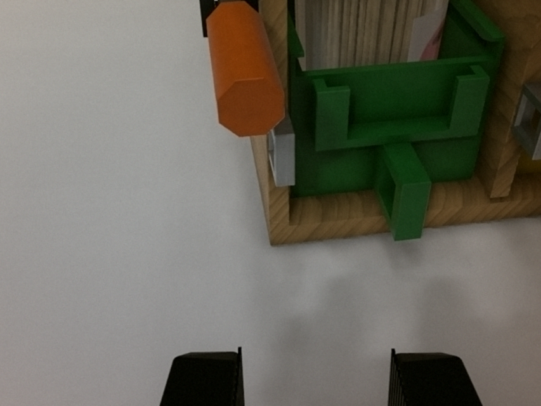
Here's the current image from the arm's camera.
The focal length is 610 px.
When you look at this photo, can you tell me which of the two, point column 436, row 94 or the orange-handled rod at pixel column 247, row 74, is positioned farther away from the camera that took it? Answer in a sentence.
Point column 436, row 94 is farther.
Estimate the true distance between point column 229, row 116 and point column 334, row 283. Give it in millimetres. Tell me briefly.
Straight line: 84 mm.
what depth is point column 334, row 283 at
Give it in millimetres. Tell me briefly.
Looks like 178 mm.
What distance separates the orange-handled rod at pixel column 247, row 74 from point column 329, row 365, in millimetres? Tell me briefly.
~85 mm
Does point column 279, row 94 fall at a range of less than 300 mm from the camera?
yes
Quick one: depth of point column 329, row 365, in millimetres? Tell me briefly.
Estimated at 157 mm.
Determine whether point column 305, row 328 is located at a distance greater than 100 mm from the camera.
yes
